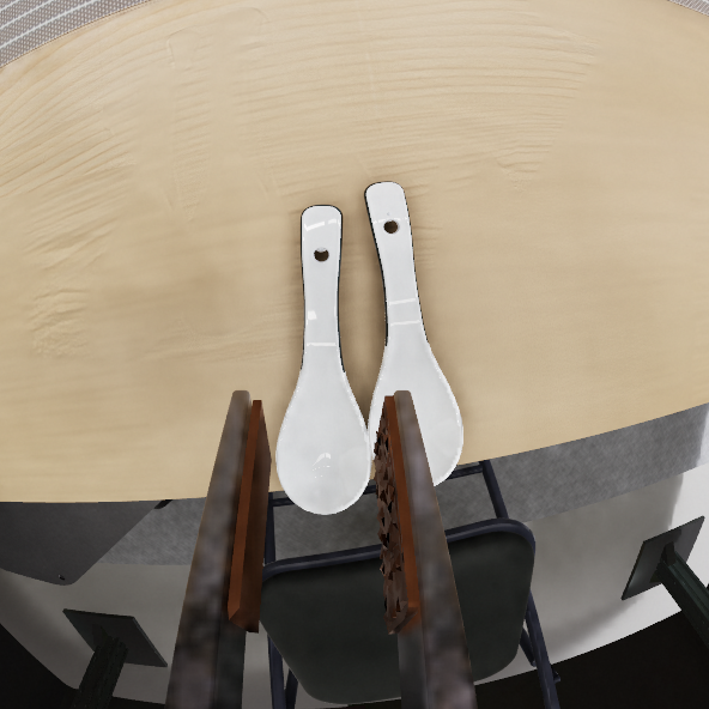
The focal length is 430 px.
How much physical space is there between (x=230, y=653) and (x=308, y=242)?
0.467ft

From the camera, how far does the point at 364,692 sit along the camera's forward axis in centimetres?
54.2

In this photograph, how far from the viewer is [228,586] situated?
0.211ft

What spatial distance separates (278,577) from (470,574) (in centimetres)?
23.2

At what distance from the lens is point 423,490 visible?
77 mm

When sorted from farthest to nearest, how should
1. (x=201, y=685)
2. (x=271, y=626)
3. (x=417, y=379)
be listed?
1. (x=271, y=626)
2. (x=417, y=379)
3. (x=201, y=685)

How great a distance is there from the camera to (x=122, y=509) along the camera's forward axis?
0.487 m

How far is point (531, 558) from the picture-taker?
473 mm

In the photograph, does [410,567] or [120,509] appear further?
[120,509]

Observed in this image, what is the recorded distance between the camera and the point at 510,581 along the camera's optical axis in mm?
471

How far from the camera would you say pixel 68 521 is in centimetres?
49.1

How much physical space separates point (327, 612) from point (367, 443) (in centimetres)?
39.4

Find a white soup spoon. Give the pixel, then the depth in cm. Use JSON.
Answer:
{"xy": [314, 482], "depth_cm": 20.0}

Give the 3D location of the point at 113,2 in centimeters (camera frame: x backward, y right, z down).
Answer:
(-12.8, -10.7, -16.4)

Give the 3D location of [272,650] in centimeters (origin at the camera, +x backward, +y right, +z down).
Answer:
(-55.3, -12.0, 46.4)

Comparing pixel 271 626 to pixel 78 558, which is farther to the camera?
pixel 78 558

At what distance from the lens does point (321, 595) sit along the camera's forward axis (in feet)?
1.502

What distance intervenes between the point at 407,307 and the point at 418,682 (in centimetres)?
13.8
